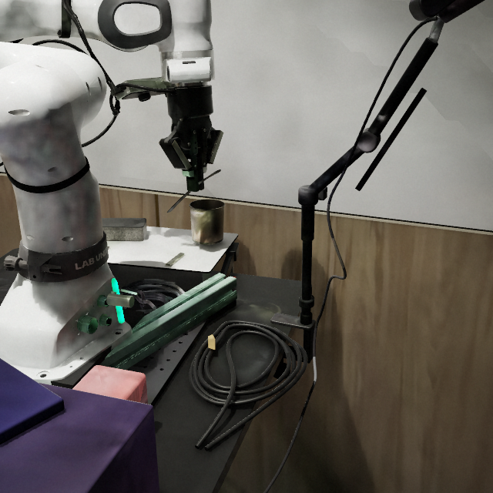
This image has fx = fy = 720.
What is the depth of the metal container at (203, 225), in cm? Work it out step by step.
True size: about 6.1 cm
Opposite edges: (191, 222), (224, 222)
Size in pixels = 224 - 191 = 33 px
Distance from the camera = focal length * true size / size in pixels = 720 * 6.1 / 33 = 133.1 cm
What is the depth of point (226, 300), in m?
1.185
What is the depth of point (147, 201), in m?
1.742
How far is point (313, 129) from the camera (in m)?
1.530
